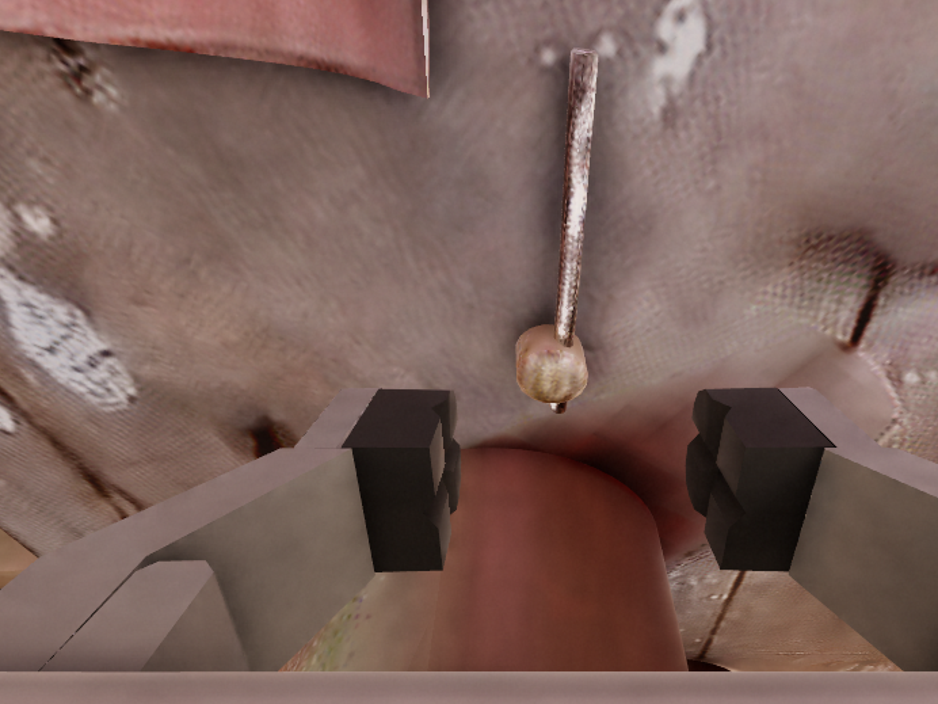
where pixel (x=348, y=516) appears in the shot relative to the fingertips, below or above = Below.
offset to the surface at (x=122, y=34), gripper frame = Left 72 mm, up 54 mm, forward 32 mm.
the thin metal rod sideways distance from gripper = Left 3 mm.
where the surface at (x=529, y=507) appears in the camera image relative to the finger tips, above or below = Below.
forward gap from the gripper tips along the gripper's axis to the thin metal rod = 42 mm.
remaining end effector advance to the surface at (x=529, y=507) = 49 mm.
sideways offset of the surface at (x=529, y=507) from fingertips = Left 8 mm.
